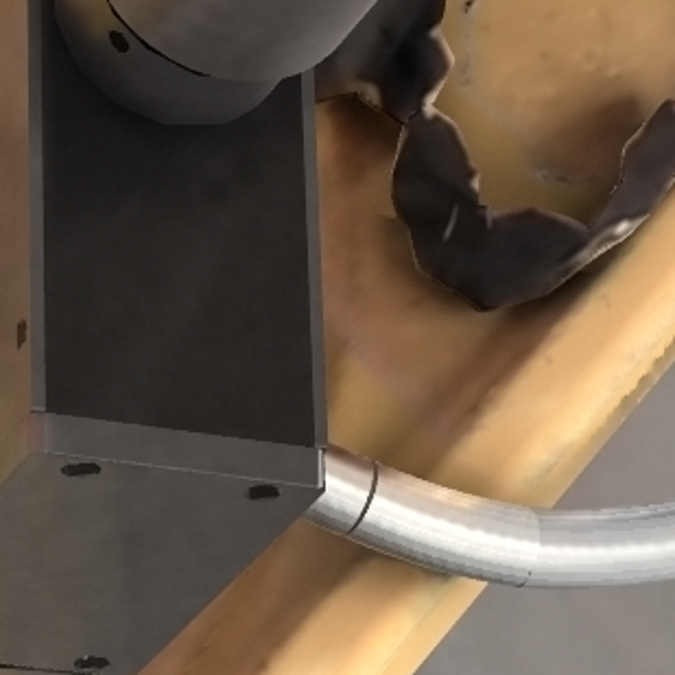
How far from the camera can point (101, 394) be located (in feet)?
2.288

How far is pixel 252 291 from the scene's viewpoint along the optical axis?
714 millimetres

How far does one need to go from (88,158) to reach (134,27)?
0.024 m

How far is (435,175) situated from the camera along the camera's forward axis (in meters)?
1.010

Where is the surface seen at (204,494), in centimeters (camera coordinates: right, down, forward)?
(-1.8, 2.2, 70.6)

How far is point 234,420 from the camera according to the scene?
704 millimetres

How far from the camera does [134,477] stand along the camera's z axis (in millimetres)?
699

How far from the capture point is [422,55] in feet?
3.388

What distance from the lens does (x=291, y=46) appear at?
2.278 ft

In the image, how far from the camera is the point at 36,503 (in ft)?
2.317

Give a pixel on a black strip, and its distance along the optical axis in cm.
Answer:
(483, 239), 100.4 cm

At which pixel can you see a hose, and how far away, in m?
[455,536], 0.962 m

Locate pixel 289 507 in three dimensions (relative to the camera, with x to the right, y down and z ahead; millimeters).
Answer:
(-7, 24, 711)

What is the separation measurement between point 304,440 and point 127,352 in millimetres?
28

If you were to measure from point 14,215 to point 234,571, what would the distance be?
63 millimetres
